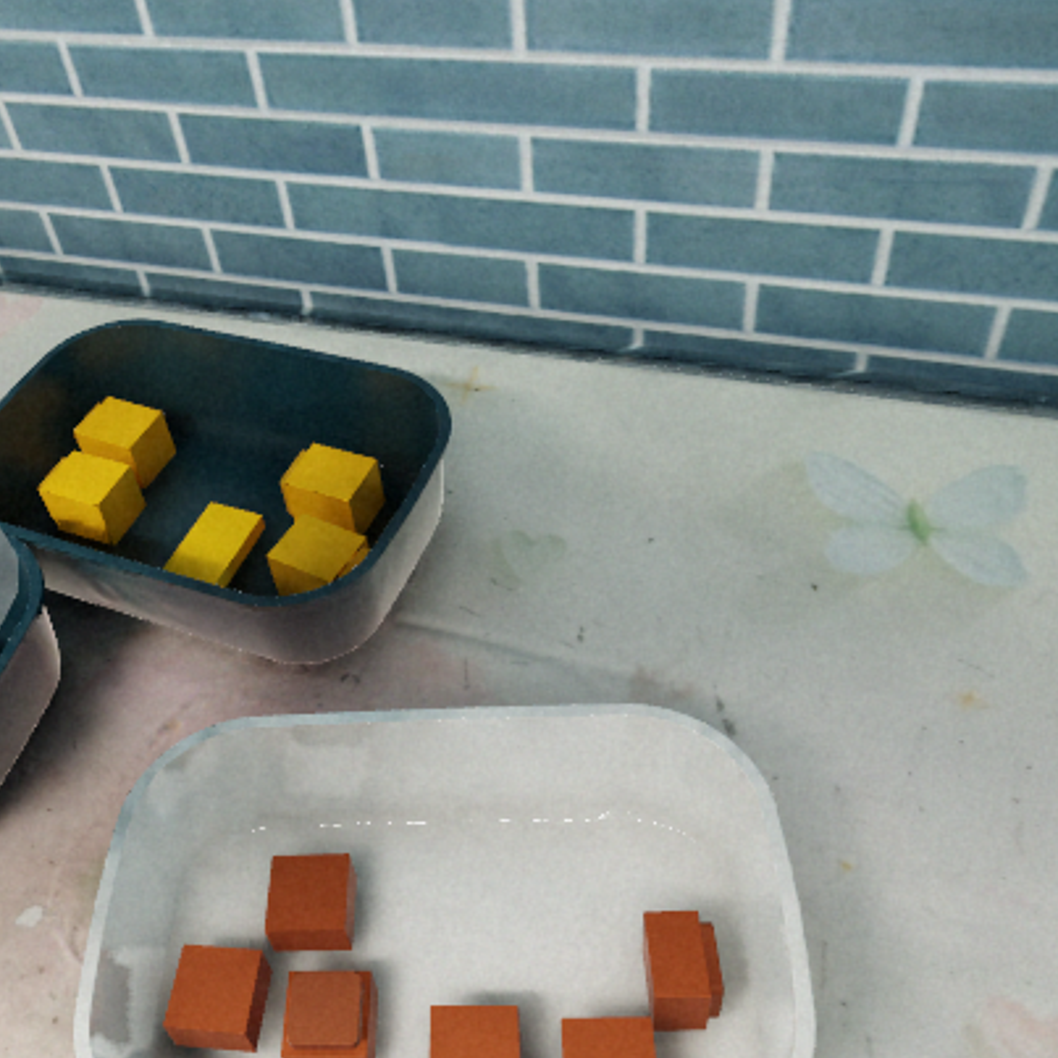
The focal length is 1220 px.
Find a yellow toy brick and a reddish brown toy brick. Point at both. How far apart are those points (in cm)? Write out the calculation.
Yellow toy brick: at (103, 513), depth ~ 63.9 cm
Reddish brown toy brick: at (676, 946), depth ~ 43.4 cm
Gap across the image ~ 29.4 cm
Depth gap = 63.9 - 43.4 = 20.5 cm
Straight-line distance = sqrt(gap across the image**2 + depth gap**2) = sqrt(29.4**2 + 20.5**2) = 35.8 cm
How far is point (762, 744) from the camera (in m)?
0.522
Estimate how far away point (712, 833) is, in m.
0.483
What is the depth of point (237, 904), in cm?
50.4
